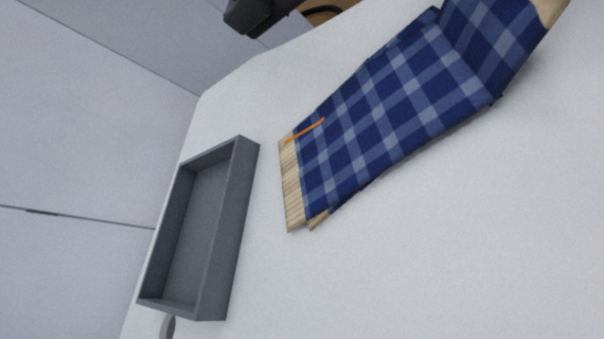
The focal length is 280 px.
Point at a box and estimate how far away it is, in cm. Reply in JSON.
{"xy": [206, 217], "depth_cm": 47.1}
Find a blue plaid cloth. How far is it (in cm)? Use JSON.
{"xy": [329, 158], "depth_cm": 31.5}
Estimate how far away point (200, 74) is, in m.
0.866
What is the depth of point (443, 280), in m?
0.204
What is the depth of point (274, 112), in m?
0.452
